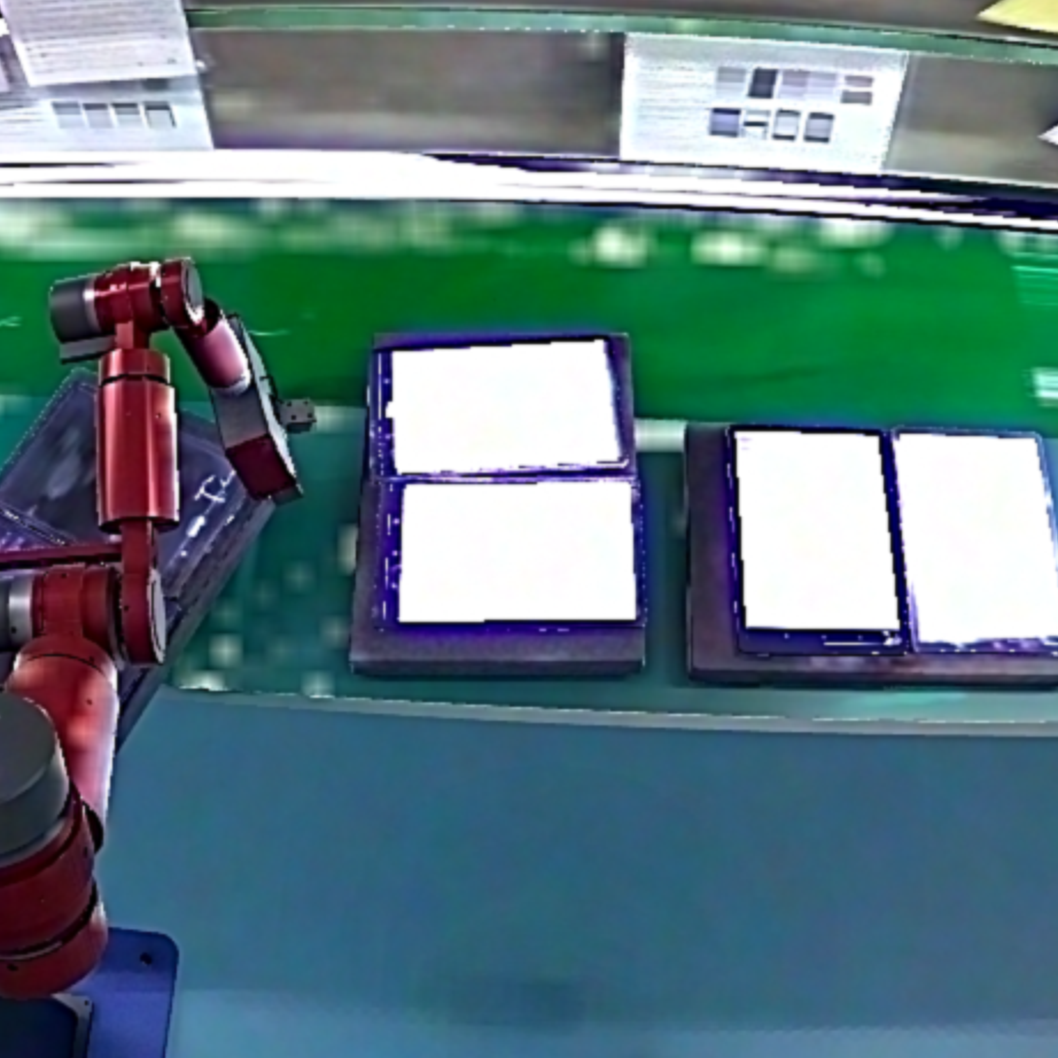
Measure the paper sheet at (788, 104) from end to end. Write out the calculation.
True size ≈ 30.3 cm
Edge pixels: (622, 95), (894, 111)
Apparent size = √((894 - 622)² + (111 - 95)²) = 272 px
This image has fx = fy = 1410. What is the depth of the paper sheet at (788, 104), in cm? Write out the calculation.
Distance = focal length · true size / apparent size = 1410 · 30.3 / 272 = 157.1 cm
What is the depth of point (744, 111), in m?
1.49
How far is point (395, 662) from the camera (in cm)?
129.8
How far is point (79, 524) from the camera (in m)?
1.33
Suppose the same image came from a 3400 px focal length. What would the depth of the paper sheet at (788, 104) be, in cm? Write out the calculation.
Distance = focal length · true size / apparent size = 3400 · 30.3 / 272 = 378.8 cm
